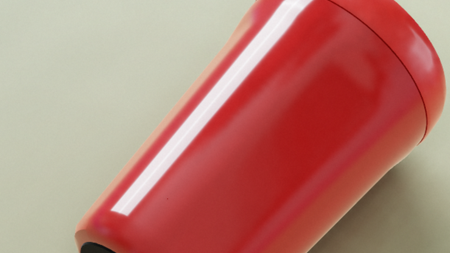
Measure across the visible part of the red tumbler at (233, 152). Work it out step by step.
True size ≈ 7.3 cm
Edges: (174, 105), (329, 229)
Size in pixels = √((329 − 174)² + (229 − 105)²) = 198 px
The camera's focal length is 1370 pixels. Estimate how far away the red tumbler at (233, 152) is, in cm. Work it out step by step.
Depth = focal length × true size / size in pixels = 1370 × 7.3 / 198 = 50.5 cm
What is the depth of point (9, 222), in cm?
54.9
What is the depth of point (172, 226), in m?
0.468
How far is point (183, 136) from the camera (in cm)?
48.8
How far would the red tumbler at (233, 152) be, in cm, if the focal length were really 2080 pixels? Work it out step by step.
Depth = focal length × true size / size in pixels = 2080 × 7.3 / 198 = 76.7 cm
